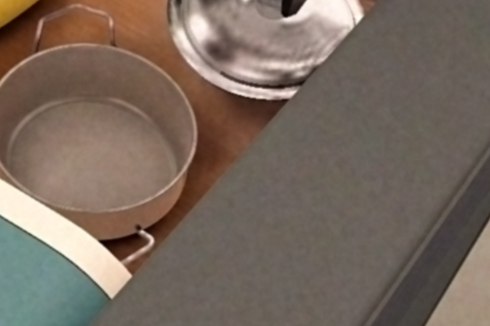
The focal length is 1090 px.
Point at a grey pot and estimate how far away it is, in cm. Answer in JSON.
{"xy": [99, 165], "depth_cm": 49.3}
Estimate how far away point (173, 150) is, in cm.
50.2
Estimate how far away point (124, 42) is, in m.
0.54
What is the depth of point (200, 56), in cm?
48.3
